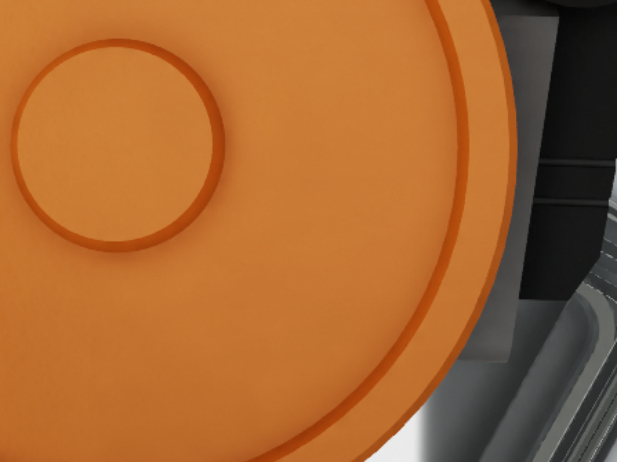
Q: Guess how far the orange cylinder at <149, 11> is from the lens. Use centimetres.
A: The camera is 10 cm from the orange cylinder at <149, 11>.
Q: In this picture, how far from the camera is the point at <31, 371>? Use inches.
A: It's roughly 4 in from the lens.
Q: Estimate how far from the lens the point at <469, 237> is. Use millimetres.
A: About 99 mm.
